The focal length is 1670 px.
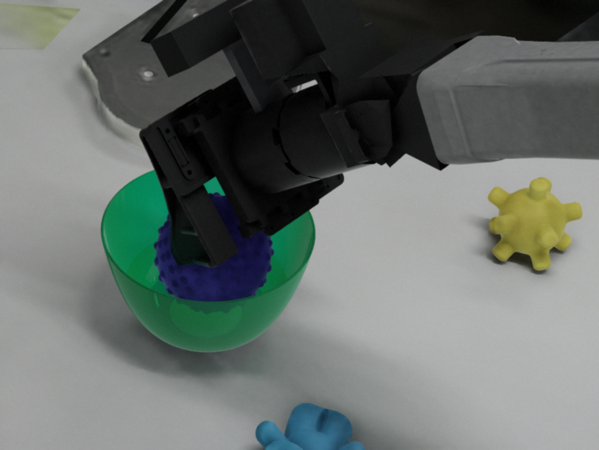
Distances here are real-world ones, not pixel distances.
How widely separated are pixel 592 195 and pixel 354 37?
17.21 inches

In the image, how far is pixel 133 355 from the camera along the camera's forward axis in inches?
46.70

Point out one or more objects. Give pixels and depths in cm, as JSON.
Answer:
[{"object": "yellow spiky toy", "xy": [532, 234], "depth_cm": 126.0}]

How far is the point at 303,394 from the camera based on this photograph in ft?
3.834

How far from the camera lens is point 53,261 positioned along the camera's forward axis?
4.118ft

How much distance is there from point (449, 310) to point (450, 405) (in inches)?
3.77

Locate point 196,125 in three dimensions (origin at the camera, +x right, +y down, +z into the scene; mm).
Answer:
(-66, -63, 1060)

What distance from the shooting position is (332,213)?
1.318m

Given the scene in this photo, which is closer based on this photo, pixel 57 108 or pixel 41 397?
pixel 41 397

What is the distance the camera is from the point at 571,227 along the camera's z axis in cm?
132.4

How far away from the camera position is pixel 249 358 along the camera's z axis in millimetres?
1191

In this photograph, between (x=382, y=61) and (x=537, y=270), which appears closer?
(x=382, y=61)

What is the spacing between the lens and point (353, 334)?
121.7cm

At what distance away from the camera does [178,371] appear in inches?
46.37

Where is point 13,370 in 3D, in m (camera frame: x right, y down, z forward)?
(-0.201, 0.102, 1.168)

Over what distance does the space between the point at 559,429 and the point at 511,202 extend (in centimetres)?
19.5

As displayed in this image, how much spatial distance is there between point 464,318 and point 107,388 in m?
0.271

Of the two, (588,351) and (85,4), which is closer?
(588,351)
